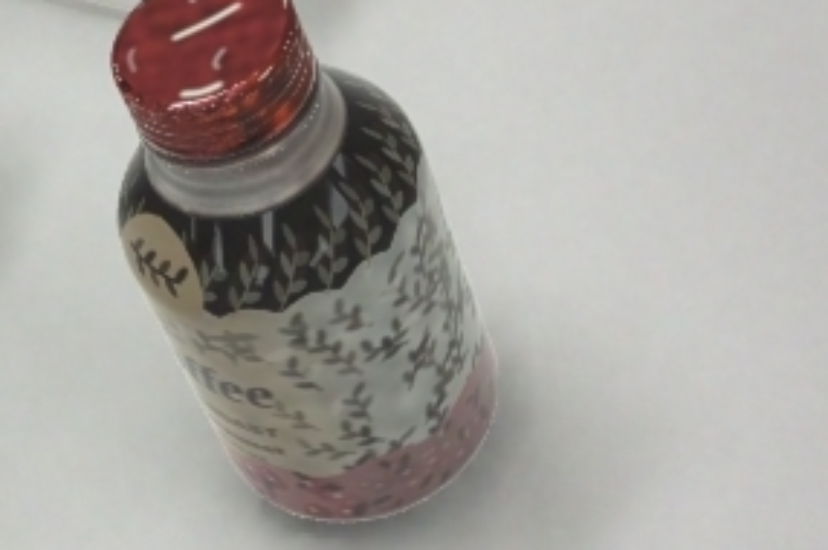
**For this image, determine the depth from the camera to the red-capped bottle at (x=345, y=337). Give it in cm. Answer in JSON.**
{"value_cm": 45.9}

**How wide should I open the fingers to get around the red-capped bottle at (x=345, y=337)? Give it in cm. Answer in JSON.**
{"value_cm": 6.2}

